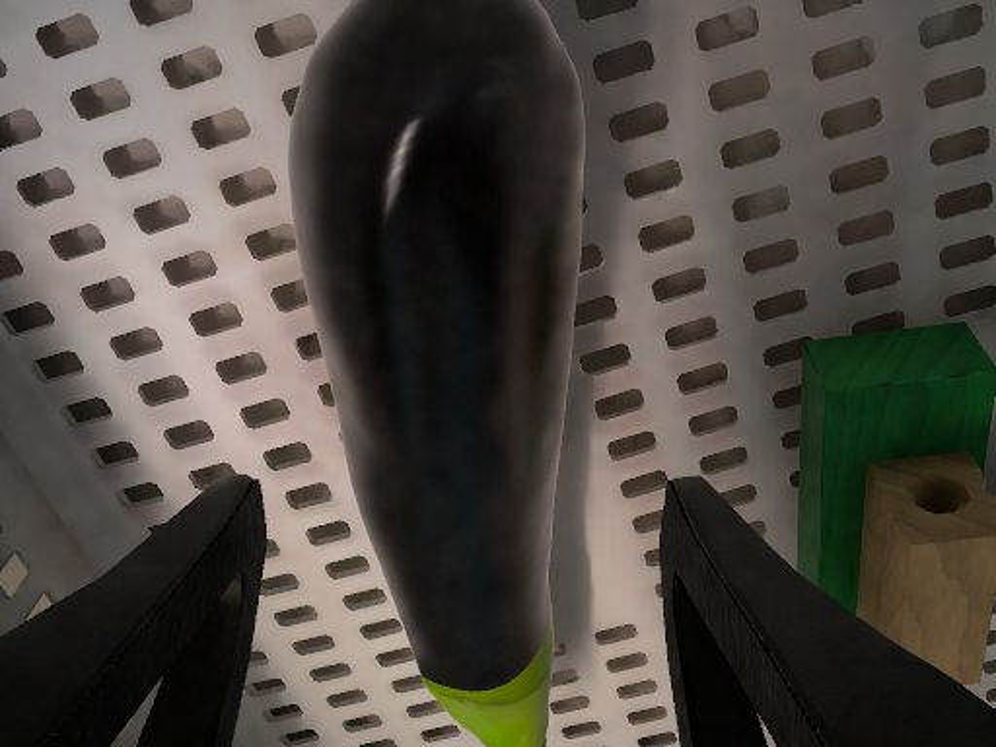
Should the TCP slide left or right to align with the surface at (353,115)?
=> Confirmed: left.
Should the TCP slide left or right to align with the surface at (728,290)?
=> Confirmed: right.
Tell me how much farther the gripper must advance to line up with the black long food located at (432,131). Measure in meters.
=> Roughly 0.007 m.
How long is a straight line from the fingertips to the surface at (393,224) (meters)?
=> approx 0.042 m
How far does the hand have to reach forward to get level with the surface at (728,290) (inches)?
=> The surface at (728,290): 2.2 in.
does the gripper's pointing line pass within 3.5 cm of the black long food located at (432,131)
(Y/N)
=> N
